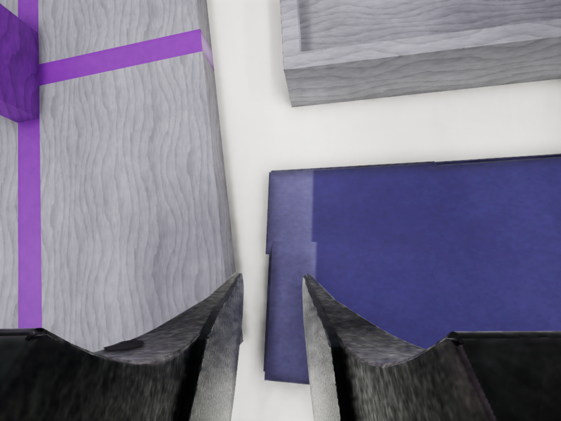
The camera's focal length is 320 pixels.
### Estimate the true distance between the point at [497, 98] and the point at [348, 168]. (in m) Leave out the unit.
0.090

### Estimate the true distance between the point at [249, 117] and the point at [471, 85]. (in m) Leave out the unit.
0.124

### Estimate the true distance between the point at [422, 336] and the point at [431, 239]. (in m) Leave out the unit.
0.047

